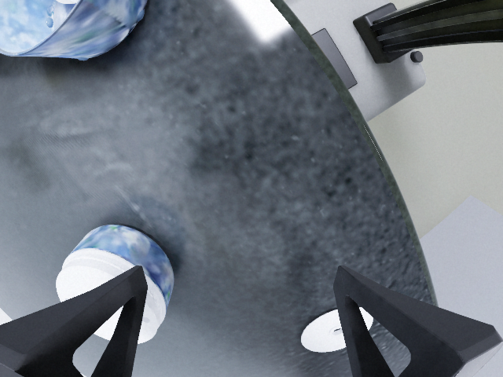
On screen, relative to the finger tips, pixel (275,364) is lower.
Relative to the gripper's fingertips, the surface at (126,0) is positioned 0.06 meters to the left, 0.14 meters up and 0.05 meters forward.
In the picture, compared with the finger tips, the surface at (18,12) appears higher.
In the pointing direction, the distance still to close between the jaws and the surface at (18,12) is 0.04 meters.
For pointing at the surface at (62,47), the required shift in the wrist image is up.
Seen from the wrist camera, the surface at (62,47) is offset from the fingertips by 0.09 meters to the left.
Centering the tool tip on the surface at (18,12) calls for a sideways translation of 0.14 meters to the left.
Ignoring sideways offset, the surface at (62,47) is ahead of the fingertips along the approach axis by 0.03 meters.
